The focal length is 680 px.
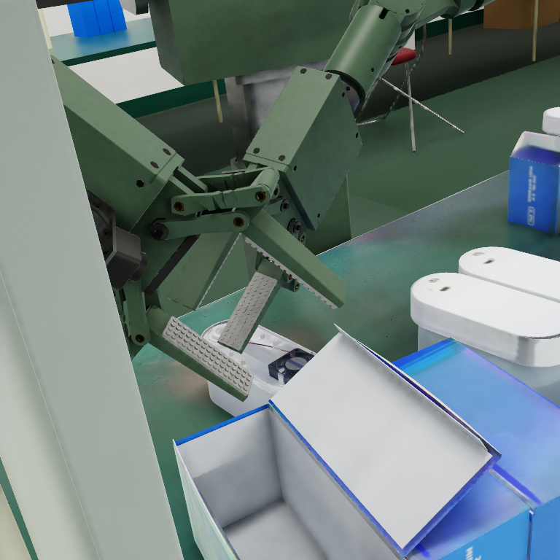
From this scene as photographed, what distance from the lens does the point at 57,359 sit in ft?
0.79

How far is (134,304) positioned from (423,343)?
375 mm

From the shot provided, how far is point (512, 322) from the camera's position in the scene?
2.015 ft

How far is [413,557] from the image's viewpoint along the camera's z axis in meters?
0.39

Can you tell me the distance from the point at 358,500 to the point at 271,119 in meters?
0.29

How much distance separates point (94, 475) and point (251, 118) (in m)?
0.73

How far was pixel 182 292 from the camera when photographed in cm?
48.0

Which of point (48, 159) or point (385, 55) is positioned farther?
point (385, 55)

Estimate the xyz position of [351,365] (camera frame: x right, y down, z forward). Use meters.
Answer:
(0.053, 0.063, 0.504)

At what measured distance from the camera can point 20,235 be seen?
0.721ft

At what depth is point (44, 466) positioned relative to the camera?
286 millimetres

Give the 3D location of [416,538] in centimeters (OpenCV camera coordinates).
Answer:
(7.9, 14.9, 39.3)

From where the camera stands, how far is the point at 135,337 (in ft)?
1.37

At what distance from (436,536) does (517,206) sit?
687 mm

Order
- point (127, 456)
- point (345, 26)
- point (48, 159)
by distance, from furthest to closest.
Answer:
point (345, 26) > point (127, 456) > point (48, 159)

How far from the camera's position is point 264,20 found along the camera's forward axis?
2.804ft

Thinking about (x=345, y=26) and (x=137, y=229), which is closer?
(x=137, y=229)

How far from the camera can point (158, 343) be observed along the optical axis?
42.5 centimetres

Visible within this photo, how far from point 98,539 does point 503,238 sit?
80.4cm

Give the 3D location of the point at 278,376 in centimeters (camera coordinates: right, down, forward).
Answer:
(-0.2, 8.6, 60.8)

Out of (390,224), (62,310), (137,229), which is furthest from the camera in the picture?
(390,224)

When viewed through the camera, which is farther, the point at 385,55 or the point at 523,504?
the point at 385,55

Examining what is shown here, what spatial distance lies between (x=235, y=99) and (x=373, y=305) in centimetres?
36.6
